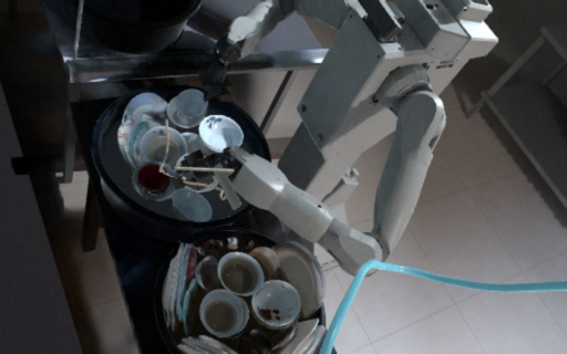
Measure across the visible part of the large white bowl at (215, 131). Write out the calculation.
True size ≈ 13.9 cm
Edge pixels: (201, 138), (238, 126)
Size in pixels = √((238 - 201)² + (138 - 126)²) = 39 px
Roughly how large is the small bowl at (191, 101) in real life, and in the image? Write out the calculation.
True size ≈ 10.5 cm
Edge pixels: (177, 111), (203, 96)
Size in pixels = √((203 - 177)² + (111 - 96)²) = 30 px
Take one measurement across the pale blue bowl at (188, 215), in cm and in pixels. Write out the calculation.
True size ≈ 11.6 cm
Edge pixels: (172, 204), (209, 204)
Size in pixels = 209 - 172 = 37 px
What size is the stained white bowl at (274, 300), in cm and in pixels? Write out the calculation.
True size ≈ 14.2 cm
Edge pixels: (260, 319), (293, 286)
Size in pixels = √((293 - 260)² + (319 - 286)²) = 47 px
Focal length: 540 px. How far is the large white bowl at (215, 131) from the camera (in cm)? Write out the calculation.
Distance = focal length × true size / size in pixels = 540 × 13.9 / 39 = 192.5 cm
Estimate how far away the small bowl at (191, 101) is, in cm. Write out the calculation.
Distance = focal length × true size / size in pixels = 540 × 10.5 / 30 = 189.0 cm
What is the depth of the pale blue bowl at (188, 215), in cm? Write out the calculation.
Distance = focal length × true size / size in pixels = 540 × 11.6 / 37 = 169.3 cm
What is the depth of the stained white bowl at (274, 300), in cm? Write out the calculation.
Distance = focal length × true size / size in pixels = 540 × 14.2 / 47 = 163.1 cm
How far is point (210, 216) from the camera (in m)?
1.698
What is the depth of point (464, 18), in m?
1.470
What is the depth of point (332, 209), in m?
2.371
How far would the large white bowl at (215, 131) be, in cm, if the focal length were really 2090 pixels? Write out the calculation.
Distance = focal length × true size / size in pixels = 2090 × 13.9 / 39 = 744.9 cm
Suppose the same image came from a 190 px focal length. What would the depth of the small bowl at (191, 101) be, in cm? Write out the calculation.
Distance = focal length × true size / size in pixels = 190 × 10.5 / 30 = 66.5 cm
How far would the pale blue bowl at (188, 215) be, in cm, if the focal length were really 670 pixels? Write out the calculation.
Distance = focal length × true size / size in pixels = 670 × 11.6 / 37 = 210.1 cm
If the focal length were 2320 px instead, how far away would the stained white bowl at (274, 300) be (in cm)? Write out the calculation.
Distance = focal length × true size / size in pixels = 2320 × 14.2 / 47 = 700.9 cm
